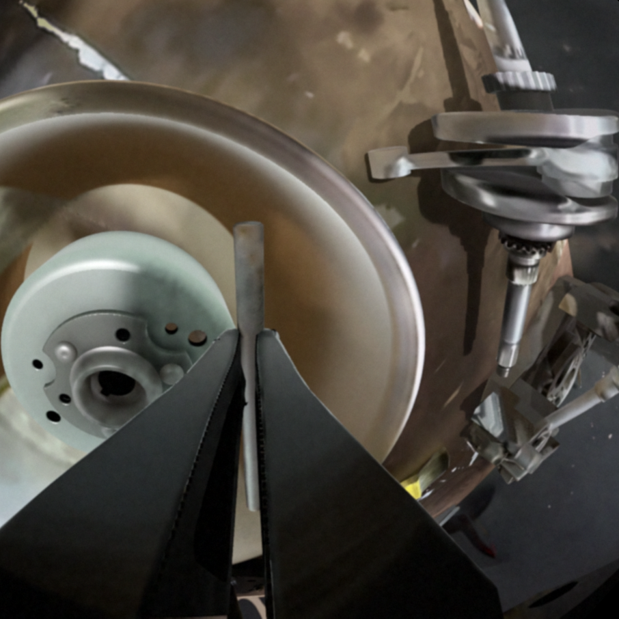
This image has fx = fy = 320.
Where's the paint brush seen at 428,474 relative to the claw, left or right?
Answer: right
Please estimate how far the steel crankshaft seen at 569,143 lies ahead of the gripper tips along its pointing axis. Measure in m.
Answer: 0.021 metres
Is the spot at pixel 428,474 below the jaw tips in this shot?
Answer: yes
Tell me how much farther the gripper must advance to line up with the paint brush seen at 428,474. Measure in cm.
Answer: 6.9 centimetres
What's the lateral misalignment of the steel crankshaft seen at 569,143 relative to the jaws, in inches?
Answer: right: 4.5 inches
